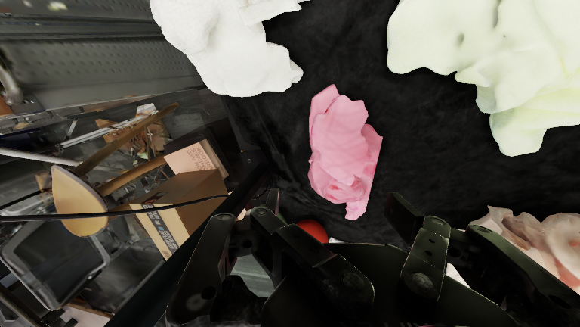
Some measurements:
### How far into the scene is the pink cloth at (358, 142), counting from the camera? Measure in centimetres.
roughly 30.9 centimetres

### Find the distance between the long thin rod at (75, 163) and the camera. Measure in centimetres.
roughly 126.1 centimetres

### I'd like to know which is nearer the camera: the stool at (72, 192) or the spot at (216, 77).
the spot at (216, 77)

